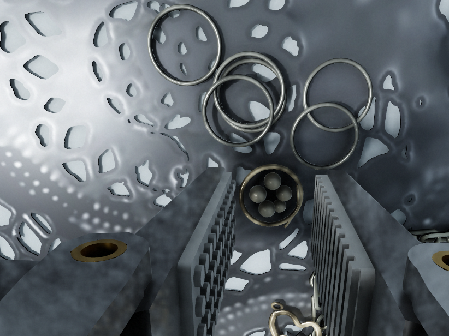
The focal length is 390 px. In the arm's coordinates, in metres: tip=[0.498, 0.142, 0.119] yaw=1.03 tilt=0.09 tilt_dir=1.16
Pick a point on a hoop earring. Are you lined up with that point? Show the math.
Hoop earring: at (271, 207)
Going straight down, the gripper lands at: (268, 190)
Gap right in the image ≈ 0.001 m
Gap up in the image ≈ -0.004 m
Image right, in the arm's axes = (cos(yaw), sin(yaw)) = (cos(1.03), sin(1.03)) = (0.515, 0.857)
Image up, in the arm's axes = (-sin(yaw), cos(yaw)) = (-0.857, 0.515)
Move = gap right * image right + gap up * image up = 0.001 * (0.515, 0.857) + (-0.004) * (-0.857, 0.515) = (0.004, -0.001) m
Target = tip + move = (0.498, 0.142) + (0.004, -0.001) = (0.502, 0.141) m
Distance to move = sqrt(0.004^2 + (-0.001)^2) = 0.004 m
Lined up (within 0.02 m)? 0.004 < 0.02, so yes
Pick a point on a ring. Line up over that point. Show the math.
Ring: at (338, 60)
Going straight down, the gripper lands at: (268, 190)
Gap right in the image ≈ 0.020 m
Gap up in the image ≈ 0.039 m
Image right, in the arm's axes = (cos(yaw), sin(yaw)) = (cos(1.03), sin(1.03)) = (0.515, 0.857)
Image up, in the arm's axes = (-sin(yaw), cos(yaw)) = (-0.857, 0.515)
Move = gap right * image right + gap up * image up = 0.020 * (0.515, 0.857) + 0.039 * (-0.857, 0.515) = (-0.023, 0.037) m
Target = tip + move = (0.498, 0.142) + (-0.023, 0.037) = (0.475, 0.179) m
Distance to move = sqrt((-0.023)^2 + 0.037^2) = 0.044 m
Already lined up (within 0.02 m)? 0.044 >= 0.02, so no
